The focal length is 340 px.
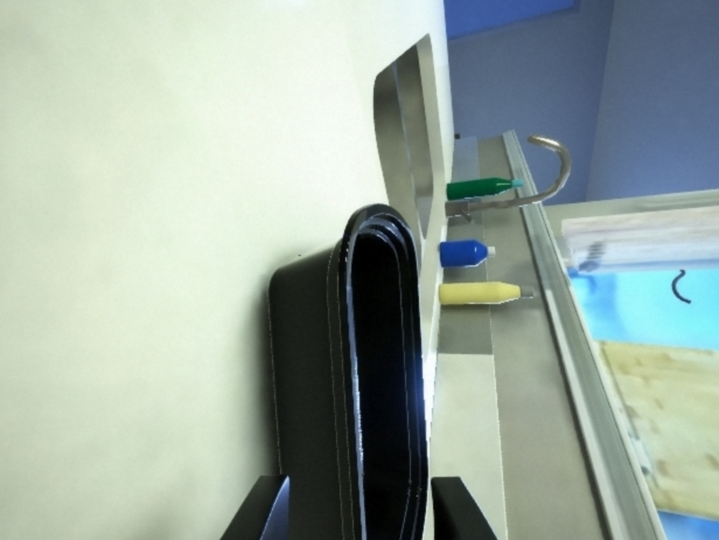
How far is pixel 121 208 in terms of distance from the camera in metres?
0.095

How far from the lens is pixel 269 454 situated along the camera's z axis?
152 mm

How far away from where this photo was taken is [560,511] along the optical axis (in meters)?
0.465

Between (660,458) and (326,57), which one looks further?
(660,458)

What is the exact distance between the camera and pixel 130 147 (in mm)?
99

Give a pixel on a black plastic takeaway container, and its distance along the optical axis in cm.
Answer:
(333, 417), 13.9 cm

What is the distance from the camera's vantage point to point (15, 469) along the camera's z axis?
2.79 inches

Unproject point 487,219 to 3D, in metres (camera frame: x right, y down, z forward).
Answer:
(0.422, -0.168, 1.128)

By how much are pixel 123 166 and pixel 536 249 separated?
990 millimetres

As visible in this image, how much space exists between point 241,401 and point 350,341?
54 mm

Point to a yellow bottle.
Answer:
[496, 293]

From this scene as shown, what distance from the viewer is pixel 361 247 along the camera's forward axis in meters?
0.225

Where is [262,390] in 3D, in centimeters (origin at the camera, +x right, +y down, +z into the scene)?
(-4.3, 5.3, 15.0)

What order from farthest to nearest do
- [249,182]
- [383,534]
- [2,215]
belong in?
[383,534]
[249,182]
[2,215]

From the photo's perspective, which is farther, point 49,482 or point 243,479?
point 243,479

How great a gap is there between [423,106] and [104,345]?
3.580 feet

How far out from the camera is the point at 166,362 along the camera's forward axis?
106 mm

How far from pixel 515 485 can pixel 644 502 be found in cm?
15.4

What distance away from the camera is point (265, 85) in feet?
0.541
